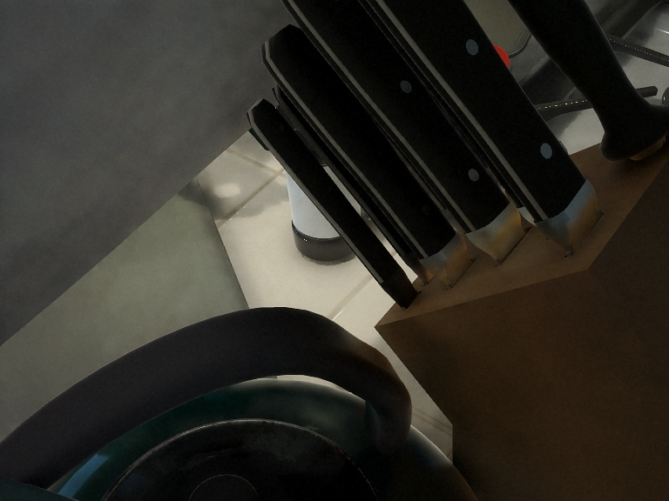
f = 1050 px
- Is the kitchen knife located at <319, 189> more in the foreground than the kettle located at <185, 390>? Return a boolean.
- false
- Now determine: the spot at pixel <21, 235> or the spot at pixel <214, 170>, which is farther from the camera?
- Comparing how far the spot at pixel <21, 235> and the spot at pixel <214, 170> are from the camera, the farther is the spot at pixel <214, 170>.
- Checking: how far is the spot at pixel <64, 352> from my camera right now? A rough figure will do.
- Relative to the camera, the spot at pixel <64, 352> sits at a depth of 56 cm.
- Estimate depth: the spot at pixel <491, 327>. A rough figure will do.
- From the lens, the spot at pixel <491, 327> is about 39 cm away.
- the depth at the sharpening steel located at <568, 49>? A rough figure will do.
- The camera sees the sharpening steel located at <568, 49> at a depth of 38 cm.
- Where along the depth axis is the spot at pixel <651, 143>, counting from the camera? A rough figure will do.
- In this image, the depth of the spot at pixel <651, 143> is roughly 38 cm.
